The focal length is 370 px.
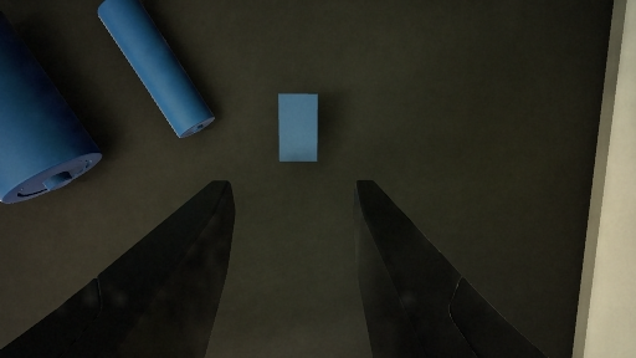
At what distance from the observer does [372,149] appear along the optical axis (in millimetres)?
143

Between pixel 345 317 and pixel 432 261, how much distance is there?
4.15 inches

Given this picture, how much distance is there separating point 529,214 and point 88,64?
181 millimetres

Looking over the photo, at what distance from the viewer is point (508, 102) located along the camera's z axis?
14.1cm

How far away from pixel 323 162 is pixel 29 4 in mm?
123

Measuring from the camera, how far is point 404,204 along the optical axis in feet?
0.480

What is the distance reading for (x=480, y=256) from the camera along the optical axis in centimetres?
14.9

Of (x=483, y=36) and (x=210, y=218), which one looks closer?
(x=210, y=218)

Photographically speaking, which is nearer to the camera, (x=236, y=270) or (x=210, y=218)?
(x=210, y=218)

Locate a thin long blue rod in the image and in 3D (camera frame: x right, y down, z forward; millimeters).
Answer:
[191, 112], at (-44, -23, 127)

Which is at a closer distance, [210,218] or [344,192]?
[210,218]

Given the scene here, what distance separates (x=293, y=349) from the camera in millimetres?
155

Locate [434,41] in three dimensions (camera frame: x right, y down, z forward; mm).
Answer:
(43, -51, 138)

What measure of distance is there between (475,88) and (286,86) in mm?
72

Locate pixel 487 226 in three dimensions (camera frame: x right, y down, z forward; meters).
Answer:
(0.068, 0.019, 0.148)

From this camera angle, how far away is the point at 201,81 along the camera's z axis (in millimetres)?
139

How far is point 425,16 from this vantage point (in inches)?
5.37

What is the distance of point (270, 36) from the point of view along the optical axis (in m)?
0.137
